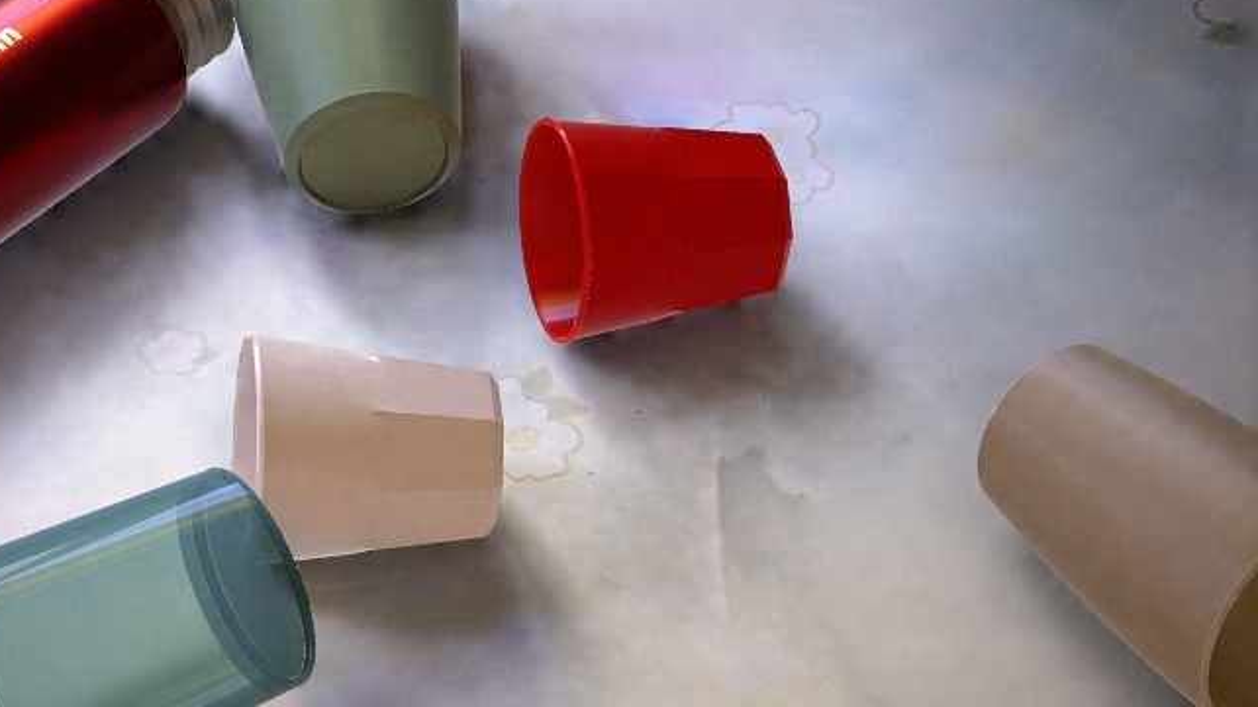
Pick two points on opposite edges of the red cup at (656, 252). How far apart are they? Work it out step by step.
Real span: about 5.5 cm
Endpoints: (656, 127), (656, 321)
Apparent span = 321 - 127 = 194 px
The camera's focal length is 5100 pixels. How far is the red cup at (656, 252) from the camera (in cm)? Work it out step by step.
Depth = focal length * real span / apparent span = 5100 * 5.5 / 194 = 144.6 cm
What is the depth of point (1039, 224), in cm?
150.5
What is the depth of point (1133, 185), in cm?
151.8
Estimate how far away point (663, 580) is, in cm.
140.2
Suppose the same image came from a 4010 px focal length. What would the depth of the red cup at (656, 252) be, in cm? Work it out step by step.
Depth = focal length * real span / apparent span = 4010 * 5.5 / 194 = 113.7 cm
